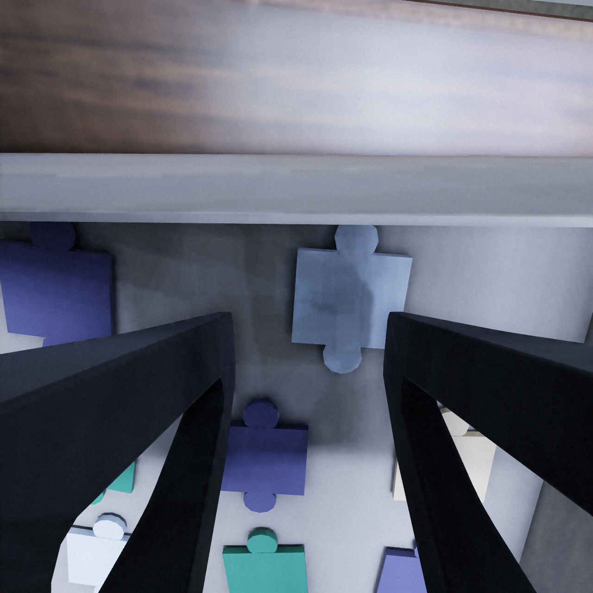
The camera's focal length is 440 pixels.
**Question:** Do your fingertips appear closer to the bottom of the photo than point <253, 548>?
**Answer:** no

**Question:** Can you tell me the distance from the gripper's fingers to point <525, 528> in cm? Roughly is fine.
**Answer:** 9

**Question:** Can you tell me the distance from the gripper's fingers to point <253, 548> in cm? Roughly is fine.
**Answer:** 8

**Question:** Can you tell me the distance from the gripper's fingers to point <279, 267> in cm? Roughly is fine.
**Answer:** 2

